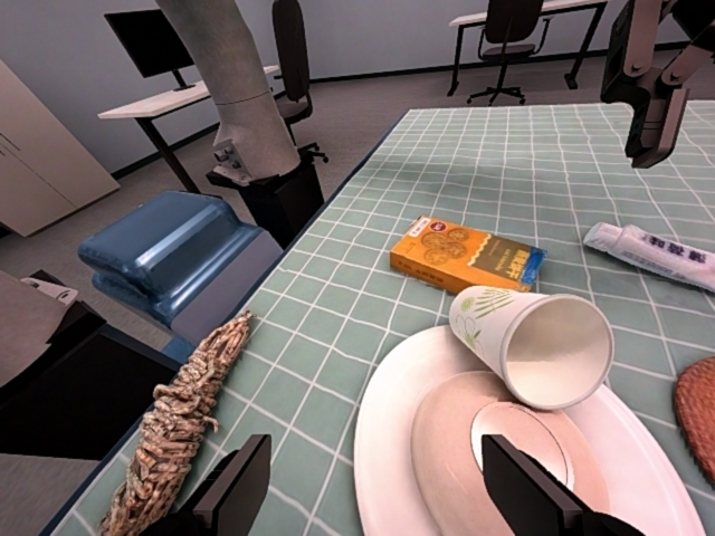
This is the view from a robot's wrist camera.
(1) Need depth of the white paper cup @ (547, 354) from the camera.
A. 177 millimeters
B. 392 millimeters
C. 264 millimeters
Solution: A. 177 millimeters
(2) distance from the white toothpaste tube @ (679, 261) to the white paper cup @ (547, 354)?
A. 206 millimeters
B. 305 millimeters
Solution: A. 206 millimeters
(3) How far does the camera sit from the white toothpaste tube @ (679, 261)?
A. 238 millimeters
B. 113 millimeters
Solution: A. 238 millimeters
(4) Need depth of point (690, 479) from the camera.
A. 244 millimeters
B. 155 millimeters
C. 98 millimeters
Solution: B. 155 millimeters
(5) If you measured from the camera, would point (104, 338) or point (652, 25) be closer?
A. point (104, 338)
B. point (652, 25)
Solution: B. point (652, 25)
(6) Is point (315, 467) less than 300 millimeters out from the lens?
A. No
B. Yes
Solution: B. Yes
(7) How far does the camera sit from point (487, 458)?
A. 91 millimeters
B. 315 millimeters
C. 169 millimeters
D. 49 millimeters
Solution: A. 91 millimeters
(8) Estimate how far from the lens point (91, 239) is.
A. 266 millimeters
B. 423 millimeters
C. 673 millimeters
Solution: B. 423 millimeters
